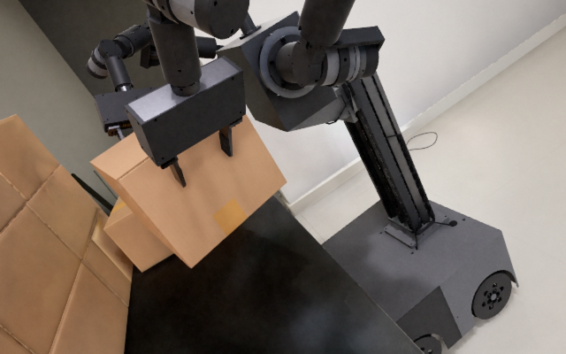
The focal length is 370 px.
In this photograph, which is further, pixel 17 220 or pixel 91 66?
pixel 91 66

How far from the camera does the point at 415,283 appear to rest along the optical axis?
4.017ft

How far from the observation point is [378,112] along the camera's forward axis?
1.202 metres

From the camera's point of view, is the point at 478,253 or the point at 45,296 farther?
the point at 478,253

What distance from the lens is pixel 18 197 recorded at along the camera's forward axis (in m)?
0.889

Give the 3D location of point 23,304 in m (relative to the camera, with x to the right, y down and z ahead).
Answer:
(-0.483, 0.238, 0.695)

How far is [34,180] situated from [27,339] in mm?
501

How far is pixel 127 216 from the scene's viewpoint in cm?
112.2

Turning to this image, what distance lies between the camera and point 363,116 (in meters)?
1.154

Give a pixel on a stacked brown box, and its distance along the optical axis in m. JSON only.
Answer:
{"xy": [23, 171], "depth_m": 0.987}

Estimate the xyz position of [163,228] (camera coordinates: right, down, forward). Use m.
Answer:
(-0.195, 0.084, 0.608)

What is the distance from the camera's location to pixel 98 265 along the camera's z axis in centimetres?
104.3

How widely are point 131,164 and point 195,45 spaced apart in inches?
10.02

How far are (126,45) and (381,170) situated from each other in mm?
922

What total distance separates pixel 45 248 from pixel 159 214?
1.499ft

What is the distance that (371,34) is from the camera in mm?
692

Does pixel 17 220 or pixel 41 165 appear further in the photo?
pixel 41 165

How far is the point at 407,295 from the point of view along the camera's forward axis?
3.947 feet
